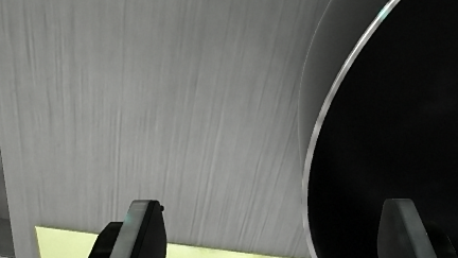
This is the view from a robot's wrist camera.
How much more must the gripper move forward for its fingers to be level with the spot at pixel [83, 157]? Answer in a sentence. Along the gripper's pointing direction, the spot at pixel [83, 157] lies ahead of the fingertips by 0.138 m.
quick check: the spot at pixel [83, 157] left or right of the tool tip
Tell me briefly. The spot at pixel [83, 157] lies to the gripper's left.
